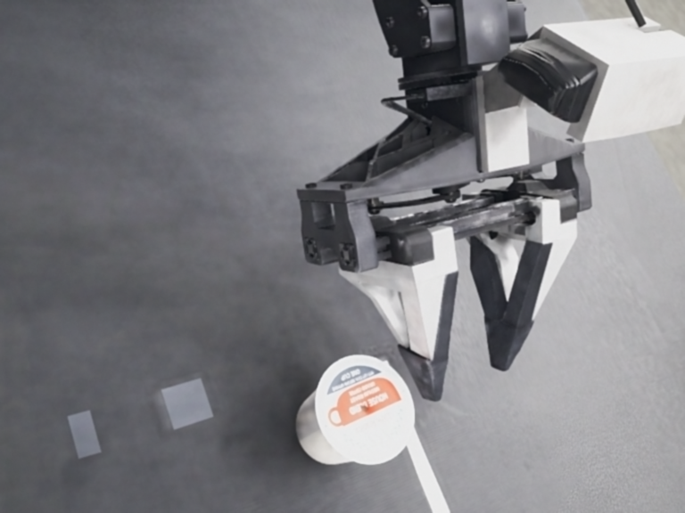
- The point at (x=193, y=297) nearer to the lens than the point at (x=397, y=199)?
(1) Yes
(2) No
- 1
- Camera-to-white coffee capsule at (x=367, y=419) range?
(1) 33.0 cm
(2) 95.6 cm
(3) 56.2 cm
(4) 162.6 cm
- 1
- distance from camera to the point at (x=258, y=252)?
(1) 39.4 cm
(2) 12.7 cm
(3) 18.6 cm
(4) 27.0 cm
- 1
- What's the distance from my viewpoint to the point at (x=467, y=480)?
(1) 82.9 cm
(2) 38.9 cm
- 2
- If I'm looking through this camera, how far away is the point at (x=109, y=297)?
(1) 73.9 cm
(2) 34.9 cm
(3) 16.5 cm
(4) 7.8 cm
- 2
- Is the point at (x=267, y=399) at less than 20 cm from the camera?
(1) Yes
(2) No
- 2
- Work out how far the point at (x=278, y=248) is from the camera's viewpoint.
(1) 40.0 cm
(2) 74.9 cm
- 1
